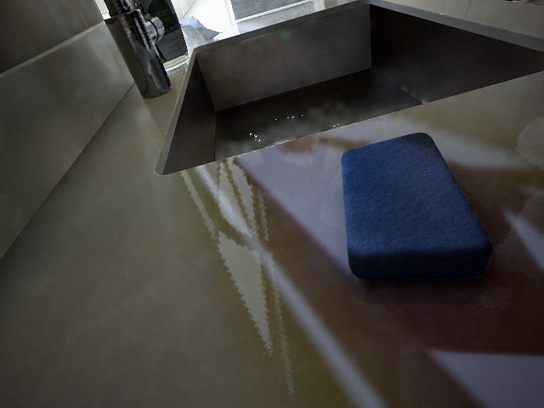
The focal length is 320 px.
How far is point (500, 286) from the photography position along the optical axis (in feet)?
0.45

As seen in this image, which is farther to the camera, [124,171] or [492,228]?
[124,171]

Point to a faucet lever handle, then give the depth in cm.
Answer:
(158, 25), 50.9 cm

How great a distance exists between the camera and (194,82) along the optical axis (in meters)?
0.63

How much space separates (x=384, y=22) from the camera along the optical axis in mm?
670

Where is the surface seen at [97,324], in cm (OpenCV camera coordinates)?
(-9.5, 6.6, 17.2)

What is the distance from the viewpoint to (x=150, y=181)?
0.28 metres

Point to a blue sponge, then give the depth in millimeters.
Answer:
(396, 239), 144 millimeters

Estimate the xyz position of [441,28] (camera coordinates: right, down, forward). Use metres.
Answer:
(0.262, -0.271, 0.487)

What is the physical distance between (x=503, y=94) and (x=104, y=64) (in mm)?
522

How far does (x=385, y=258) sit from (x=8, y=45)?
42.2cm

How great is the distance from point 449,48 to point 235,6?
1.944ft

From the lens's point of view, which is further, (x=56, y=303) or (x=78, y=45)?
(x=78, y=45)

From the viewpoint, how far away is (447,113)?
0.834 ft

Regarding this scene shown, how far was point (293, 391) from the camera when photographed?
0.12 metres

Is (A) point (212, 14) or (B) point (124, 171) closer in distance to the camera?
(B) point (124, 171)

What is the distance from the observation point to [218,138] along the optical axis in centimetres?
69.8

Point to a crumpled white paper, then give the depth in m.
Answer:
(194, 31), 0.755 m

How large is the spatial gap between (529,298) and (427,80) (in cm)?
53.4

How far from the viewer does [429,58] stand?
540mm
